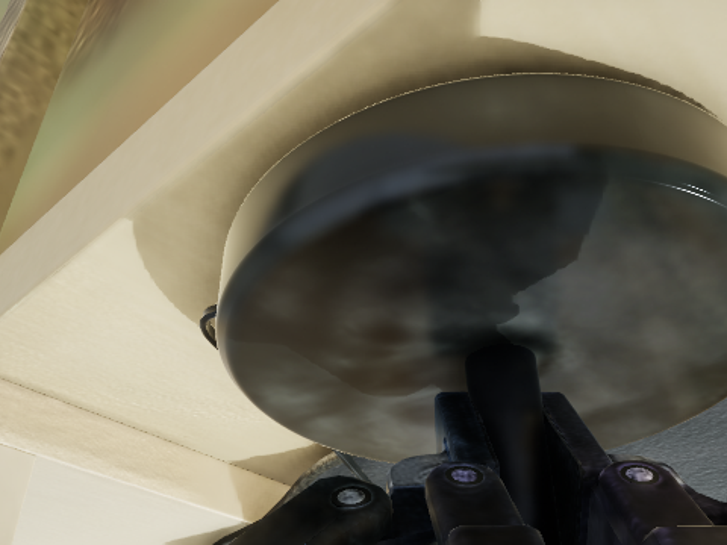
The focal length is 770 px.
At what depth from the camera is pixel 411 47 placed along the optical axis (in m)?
0.130

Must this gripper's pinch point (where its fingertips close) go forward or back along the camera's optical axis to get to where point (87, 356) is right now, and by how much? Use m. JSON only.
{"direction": "forward", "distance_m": 0.047}

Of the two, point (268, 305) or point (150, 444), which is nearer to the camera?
point (268, 305)

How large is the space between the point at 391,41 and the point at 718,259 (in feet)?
0.228

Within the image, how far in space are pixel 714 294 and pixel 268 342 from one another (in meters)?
0.087

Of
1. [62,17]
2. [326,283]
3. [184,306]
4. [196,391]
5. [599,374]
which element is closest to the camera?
[326,283]

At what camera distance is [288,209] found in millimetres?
134

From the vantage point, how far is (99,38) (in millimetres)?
425

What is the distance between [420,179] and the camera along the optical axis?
0.122 metres

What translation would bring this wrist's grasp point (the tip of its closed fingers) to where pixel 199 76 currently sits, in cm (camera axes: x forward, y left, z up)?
(0.2, 6.6, 7.9)

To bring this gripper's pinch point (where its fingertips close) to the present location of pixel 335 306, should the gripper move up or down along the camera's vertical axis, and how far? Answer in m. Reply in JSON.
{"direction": "up", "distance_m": 0.029}

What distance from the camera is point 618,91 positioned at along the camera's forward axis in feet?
0.424

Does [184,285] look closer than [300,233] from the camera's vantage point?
No

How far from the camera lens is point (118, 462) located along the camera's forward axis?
244mm

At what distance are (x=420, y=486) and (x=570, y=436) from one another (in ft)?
0.104

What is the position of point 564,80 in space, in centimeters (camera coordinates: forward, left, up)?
(12.9, -3.3, 3.2)

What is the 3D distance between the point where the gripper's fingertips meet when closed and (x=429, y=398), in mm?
19

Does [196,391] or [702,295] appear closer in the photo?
[702,295]

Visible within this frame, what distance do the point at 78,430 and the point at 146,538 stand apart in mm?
72

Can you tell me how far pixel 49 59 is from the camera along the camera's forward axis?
45.8cm

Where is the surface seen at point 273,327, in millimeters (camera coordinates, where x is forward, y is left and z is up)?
(154, 18, -11)

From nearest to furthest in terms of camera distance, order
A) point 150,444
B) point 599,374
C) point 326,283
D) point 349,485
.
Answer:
point 349,485, point 326,283, point 599,374, point 150,444

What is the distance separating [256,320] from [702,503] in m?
0.085

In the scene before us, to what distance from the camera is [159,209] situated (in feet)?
0.540

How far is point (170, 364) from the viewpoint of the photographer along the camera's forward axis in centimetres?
21.9

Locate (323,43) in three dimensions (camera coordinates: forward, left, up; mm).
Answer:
(132, 7, 39)

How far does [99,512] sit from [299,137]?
0.588 feet
